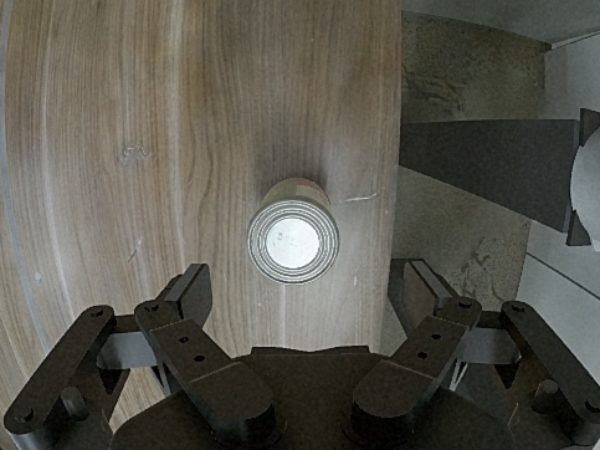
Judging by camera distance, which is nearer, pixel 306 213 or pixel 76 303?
pixel 306 213

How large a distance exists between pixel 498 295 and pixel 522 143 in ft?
3.73

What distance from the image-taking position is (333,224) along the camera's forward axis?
0.23m

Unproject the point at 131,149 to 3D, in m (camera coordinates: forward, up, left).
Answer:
(0.314, 0.076, 0.173)

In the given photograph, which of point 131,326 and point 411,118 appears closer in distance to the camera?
point 131,326

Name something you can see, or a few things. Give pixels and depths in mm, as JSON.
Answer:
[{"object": "soup can", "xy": [278, 233], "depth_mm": 229}]

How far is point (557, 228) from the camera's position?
344 millimetres

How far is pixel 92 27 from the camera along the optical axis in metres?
0.28

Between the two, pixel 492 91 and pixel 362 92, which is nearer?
pixel 362 92

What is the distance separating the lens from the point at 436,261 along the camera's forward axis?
126.7 centimetres

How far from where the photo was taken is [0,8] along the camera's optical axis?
0.855ft

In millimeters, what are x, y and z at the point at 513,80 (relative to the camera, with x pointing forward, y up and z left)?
(1066, 565, -835)

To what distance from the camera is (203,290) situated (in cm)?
13.4

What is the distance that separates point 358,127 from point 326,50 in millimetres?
80

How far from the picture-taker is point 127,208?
0.33 m

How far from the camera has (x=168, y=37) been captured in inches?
11.18

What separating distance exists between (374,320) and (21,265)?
46.3 centimetres

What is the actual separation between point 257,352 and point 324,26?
0.971ft
